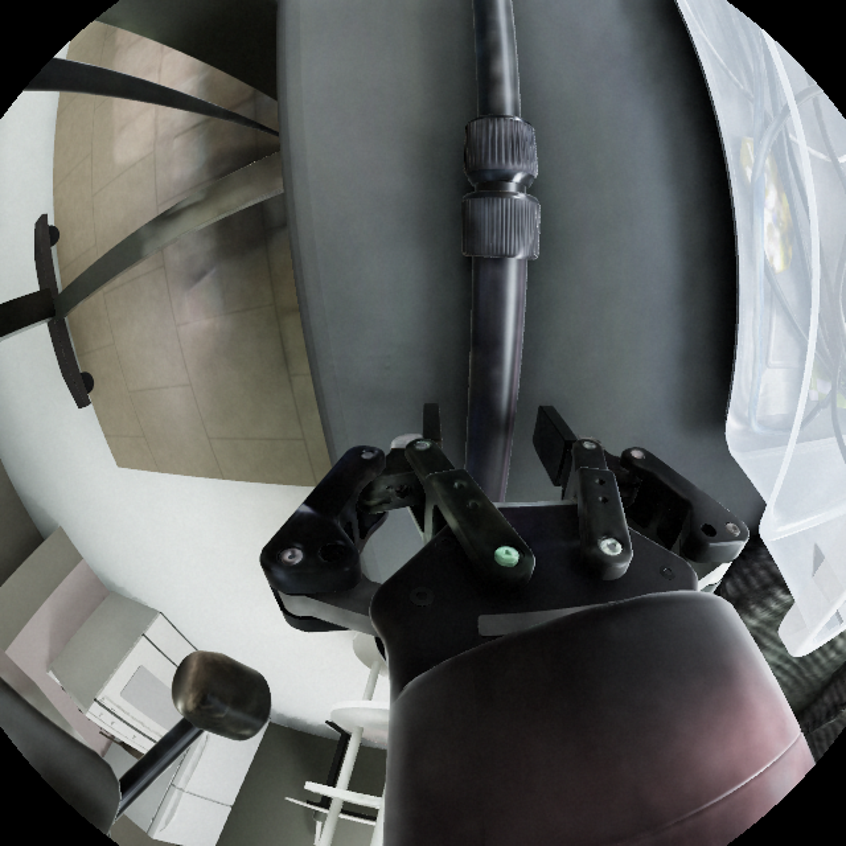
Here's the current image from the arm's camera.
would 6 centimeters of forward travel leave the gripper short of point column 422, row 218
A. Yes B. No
B. No
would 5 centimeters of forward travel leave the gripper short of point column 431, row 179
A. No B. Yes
A. No
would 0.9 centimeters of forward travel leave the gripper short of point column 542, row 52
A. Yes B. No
A. Yes
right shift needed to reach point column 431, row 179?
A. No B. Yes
A. No
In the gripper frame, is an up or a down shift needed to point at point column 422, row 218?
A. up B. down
A. up
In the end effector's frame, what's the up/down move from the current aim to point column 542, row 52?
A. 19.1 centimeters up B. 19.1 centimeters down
A. 19.1 centimeters up
